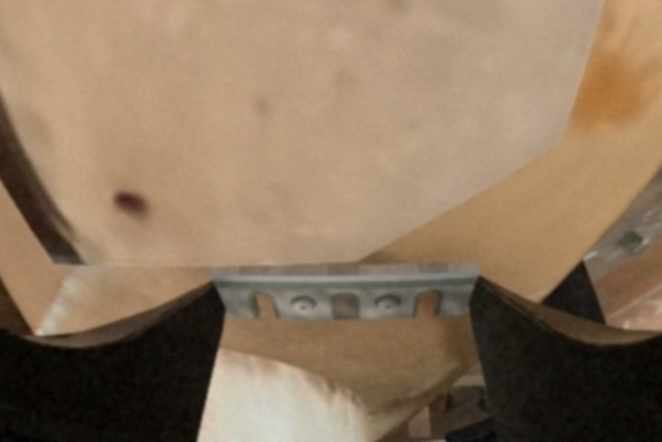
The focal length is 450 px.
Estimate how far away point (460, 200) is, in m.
0.070
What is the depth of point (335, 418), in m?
0.195
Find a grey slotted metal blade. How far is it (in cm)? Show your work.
Location: (304, 286)
Edges: (220, 294), (473, 289)
Apparent size = sqrt((473 - 220)^2 + (294 - 289)^2) = 253 px
Actual size ≈ 8.4 cm
Distance from the camera = focal length * actual size / apparent size = 450 * 8.4 / 253 = 14.9 cm
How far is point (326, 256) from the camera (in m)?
0.080
